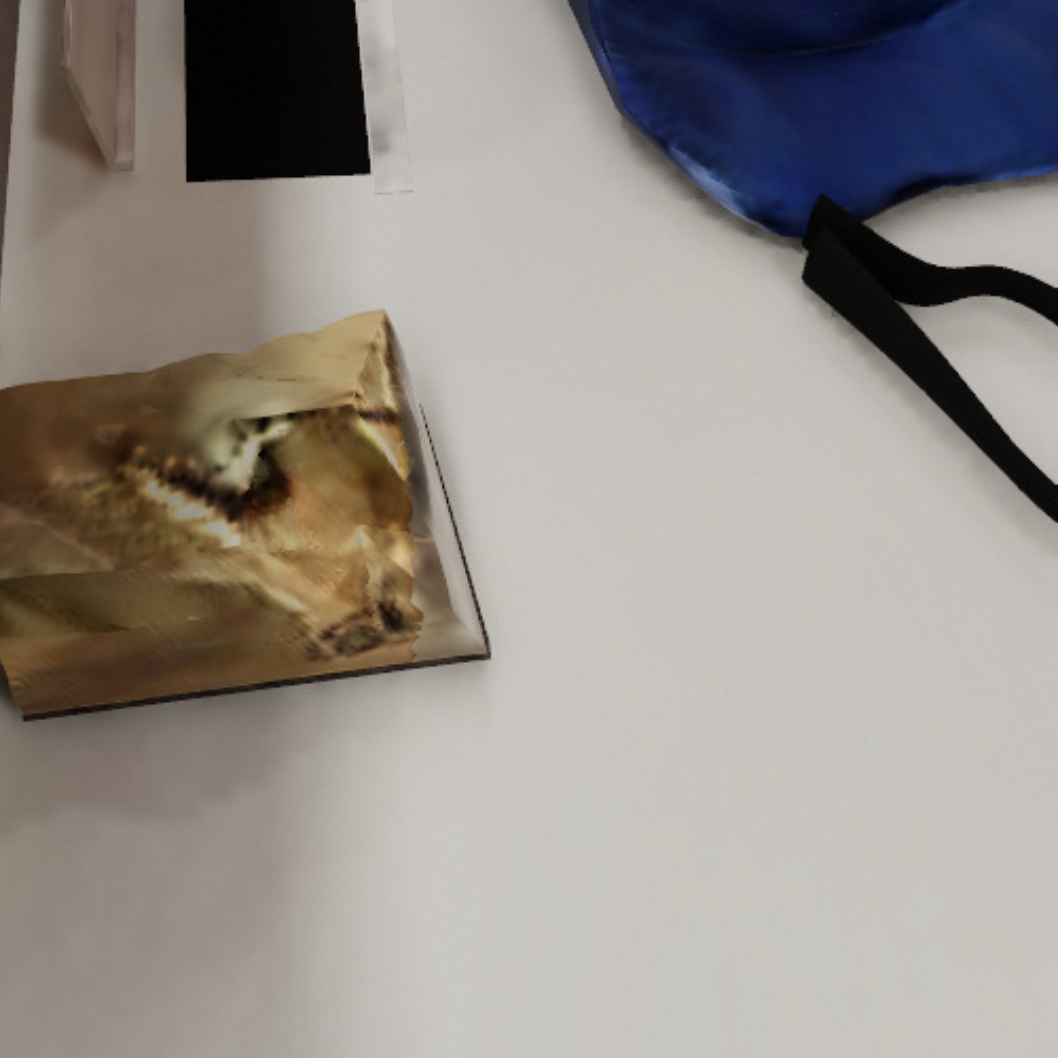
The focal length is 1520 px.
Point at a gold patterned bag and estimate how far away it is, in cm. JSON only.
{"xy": [204, 527], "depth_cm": 41.2}
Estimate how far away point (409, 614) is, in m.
0.441
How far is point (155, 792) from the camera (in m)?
0.443
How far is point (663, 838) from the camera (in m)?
0.438
